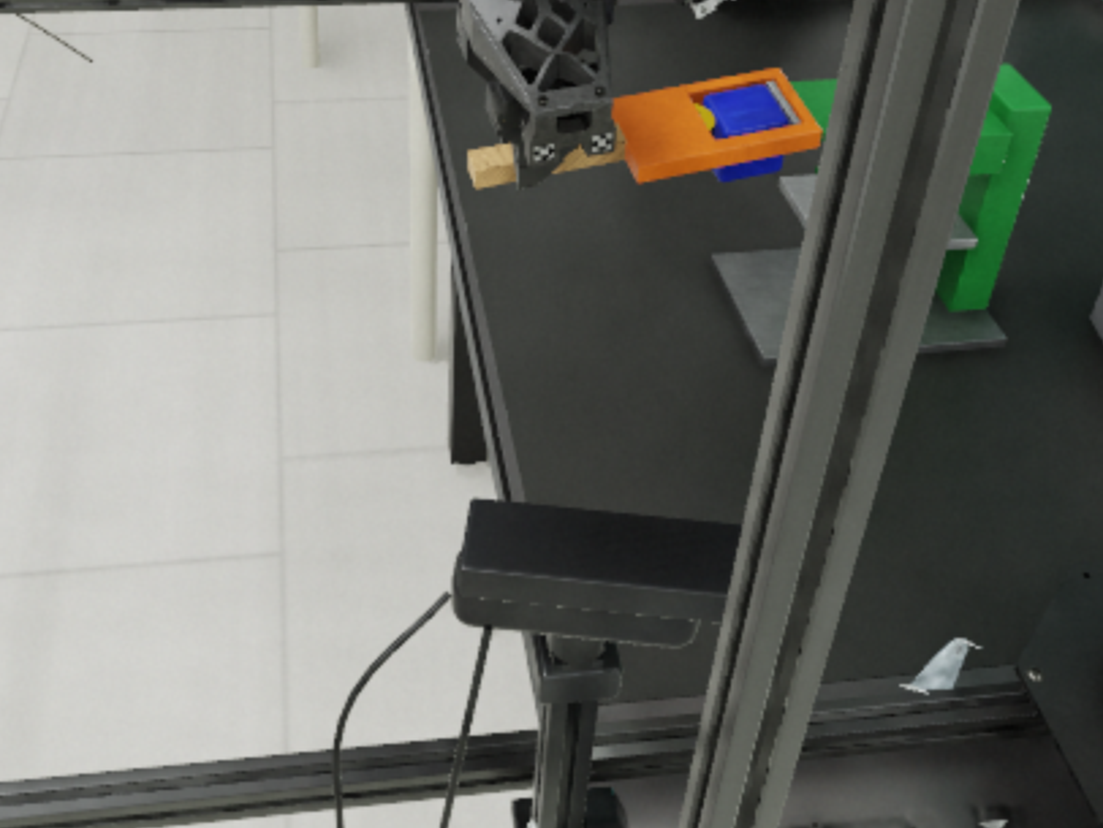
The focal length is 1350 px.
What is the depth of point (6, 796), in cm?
60.7
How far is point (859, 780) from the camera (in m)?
0.650
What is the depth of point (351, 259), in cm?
222.5
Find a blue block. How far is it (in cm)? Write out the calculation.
Location: (753, 104)
Endpoints: (714, 117), (779, 104)
Size in the image = sqrt((779 - 714)**2 + (117 - 104)**2) = 66 px
True size ~ 4.0 cm
Depth = focal length * true size / size in the image = 1350 * 4.0 / 66 = 81.8 cm
